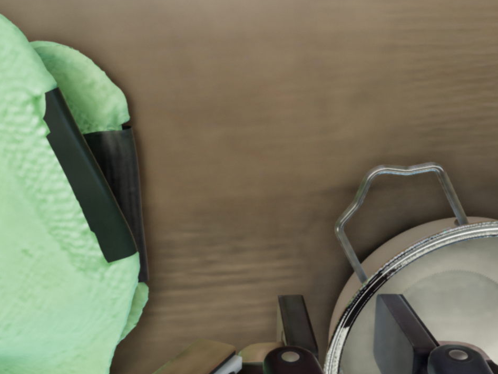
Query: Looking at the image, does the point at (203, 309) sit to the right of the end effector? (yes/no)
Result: no
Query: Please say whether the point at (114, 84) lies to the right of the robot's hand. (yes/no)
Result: no
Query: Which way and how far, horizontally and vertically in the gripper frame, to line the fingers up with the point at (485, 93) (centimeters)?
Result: right by 5 centimeters and up by 7 centimeters
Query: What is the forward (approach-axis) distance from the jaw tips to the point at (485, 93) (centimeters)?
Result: 3 centimeters
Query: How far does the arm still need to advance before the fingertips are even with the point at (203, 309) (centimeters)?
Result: 3 centimeters
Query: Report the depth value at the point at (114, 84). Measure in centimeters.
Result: 17 centimeters
